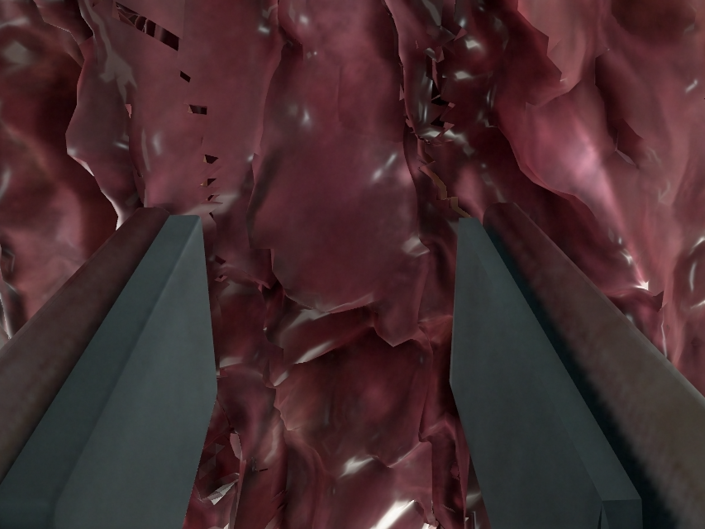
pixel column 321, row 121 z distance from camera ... 9.0 cm
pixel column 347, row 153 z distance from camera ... 9.2 cm
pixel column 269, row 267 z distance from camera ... 9.1 cm
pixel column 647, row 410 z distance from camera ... 3.9 cm
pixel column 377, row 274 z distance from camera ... 9.5 cm
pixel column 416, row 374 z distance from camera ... 11.1 cm
